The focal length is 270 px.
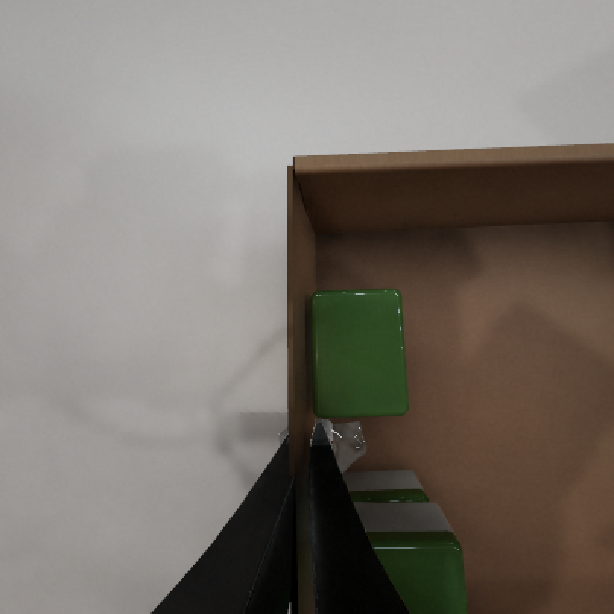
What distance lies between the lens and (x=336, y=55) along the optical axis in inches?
5.94

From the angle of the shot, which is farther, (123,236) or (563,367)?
(123,236)

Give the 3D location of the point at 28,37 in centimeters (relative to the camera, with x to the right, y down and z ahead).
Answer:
(-17.8, -17.9, 18.1)

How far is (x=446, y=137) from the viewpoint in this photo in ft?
0.464

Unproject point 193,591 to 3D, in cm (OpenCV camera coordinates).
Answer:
(-1.9, 4.9, 5.5)

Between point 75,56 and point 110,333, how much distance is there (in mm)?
179

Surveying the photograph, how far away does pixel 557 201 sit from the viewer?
0.323ft

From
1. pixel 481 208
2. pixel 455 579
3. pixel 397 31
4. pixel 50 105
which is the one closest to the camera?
pixel 455 579

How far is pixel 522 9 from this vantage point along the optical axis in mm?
133

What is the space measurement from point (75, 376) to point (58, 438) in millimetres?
35

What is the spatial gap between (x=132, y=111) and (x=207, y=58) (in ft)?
0.188

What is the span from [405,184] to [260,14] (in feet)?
0.564

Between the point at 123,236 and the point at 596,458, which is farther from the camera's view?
the point at 123,236

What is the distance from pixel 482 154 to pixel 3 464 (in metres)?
0.280

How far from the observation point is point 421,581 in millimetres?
88

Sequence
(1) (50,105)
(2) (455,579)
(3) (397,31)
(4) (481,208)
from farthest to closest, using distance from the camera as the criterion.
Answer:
(1) (50,105)
(3) (397,31)
(4) (481,208)
(2) (455,579)

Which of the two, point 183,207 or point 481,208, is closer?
point 481,208

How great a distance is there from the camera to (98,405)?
0.566 ft

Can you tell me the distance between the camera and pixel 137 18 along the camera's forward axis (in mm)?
170

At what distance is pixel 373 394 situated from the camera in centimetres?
9.2

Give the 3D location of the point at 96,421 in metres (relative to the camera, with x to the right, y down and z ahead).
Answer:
(-0.115, 0.061, 0.173)

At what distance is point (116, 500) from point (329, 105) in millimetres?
255

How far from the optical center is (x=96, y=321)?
17.3 centimetres
